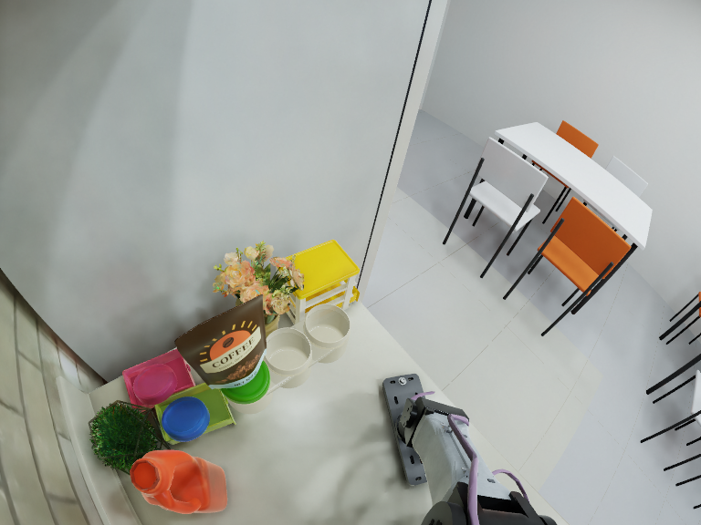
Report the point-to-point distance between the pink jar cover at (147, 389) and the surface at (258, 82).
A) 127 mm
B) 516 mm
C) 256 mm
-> B)
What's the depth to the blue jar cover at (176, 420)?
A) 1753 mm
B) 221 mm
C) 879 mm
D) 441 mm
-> D)
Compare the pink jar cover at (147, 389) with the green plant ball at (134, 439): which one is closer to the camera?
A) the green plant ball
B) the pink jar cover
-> A)
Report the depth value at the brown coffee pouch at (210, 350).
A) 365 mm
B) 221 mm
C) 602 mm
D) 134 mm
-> A)
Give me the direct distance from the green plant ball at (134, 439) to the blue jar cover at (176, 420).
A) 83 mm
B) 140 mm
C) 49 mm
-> A)
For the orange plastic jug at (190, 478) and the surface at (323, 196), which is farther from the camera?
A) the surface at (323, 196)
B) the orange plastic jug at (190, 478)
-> A)
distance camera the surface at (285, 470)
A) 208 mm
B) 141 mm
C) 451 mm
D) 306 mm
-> C)
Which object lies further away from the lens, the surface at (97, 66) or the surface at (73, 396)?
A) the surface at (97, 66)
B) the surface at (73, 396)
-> B)
